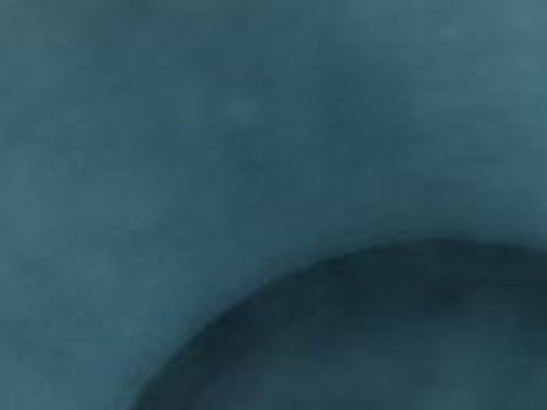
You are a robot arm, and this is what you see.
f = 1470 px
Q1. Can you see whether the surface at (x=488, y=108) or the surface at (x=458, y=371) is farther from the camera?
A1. The surface at (x=458, y=371)

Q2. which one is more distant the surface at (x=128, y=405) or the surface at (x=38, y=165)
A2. The surface at (x=128, y=405)

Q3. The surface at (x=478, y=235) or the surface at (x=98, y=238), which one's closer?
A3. The surface at (x=98, y=238)

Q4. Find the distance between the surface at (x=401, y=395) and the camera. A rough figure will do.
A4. 12 centimeters

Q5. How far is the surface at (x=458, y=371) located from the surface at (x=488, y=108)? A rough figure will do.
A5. 3 centimeters

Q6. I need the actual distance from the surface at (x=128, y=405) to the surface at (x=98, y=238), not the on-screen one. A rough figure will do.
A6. 3 centimeters

